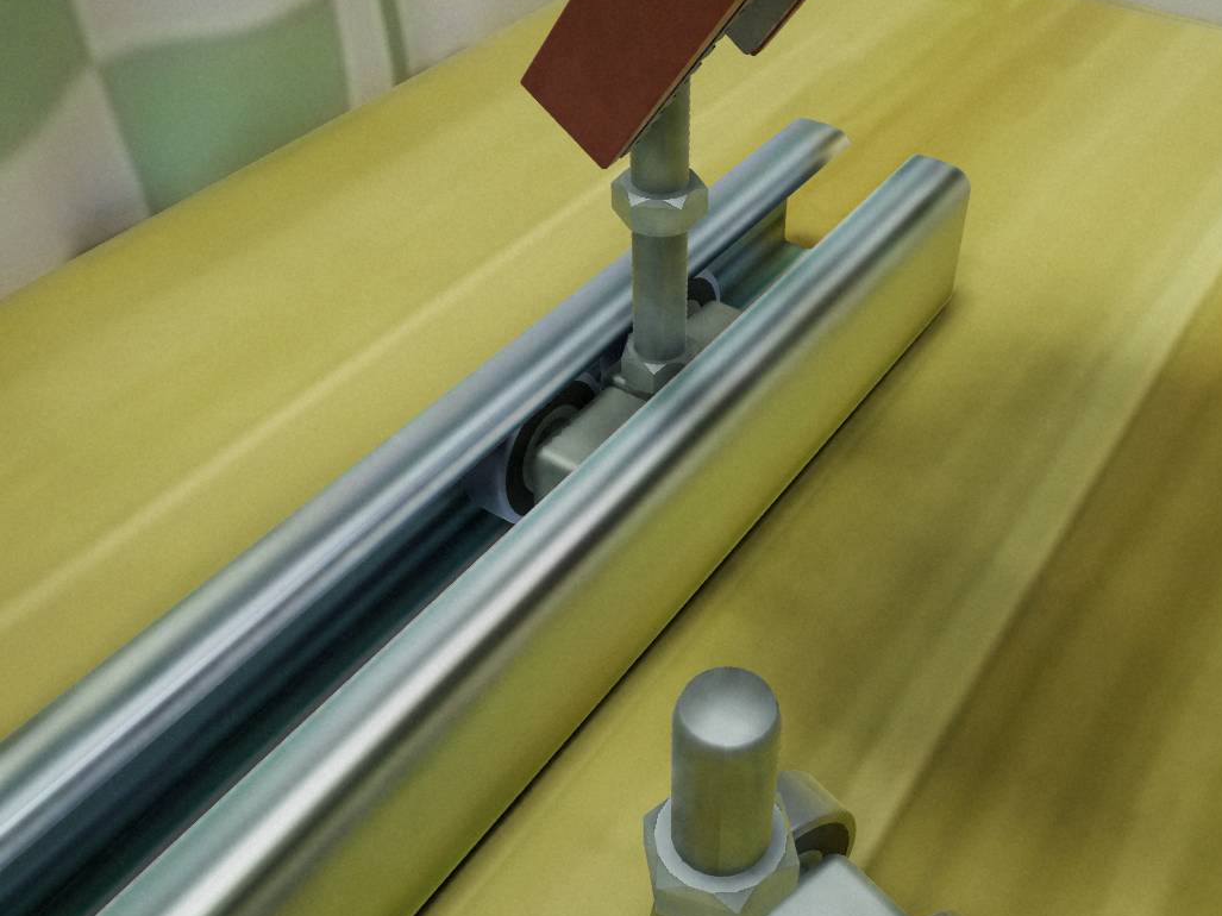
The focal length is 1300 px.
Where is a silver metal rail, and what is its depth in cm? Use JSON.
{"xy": [405, 650], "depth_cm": 20.1}
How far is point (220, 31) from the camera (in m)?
0.376
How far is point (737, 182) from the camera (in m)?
0.311
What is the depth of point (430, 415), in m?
0.242
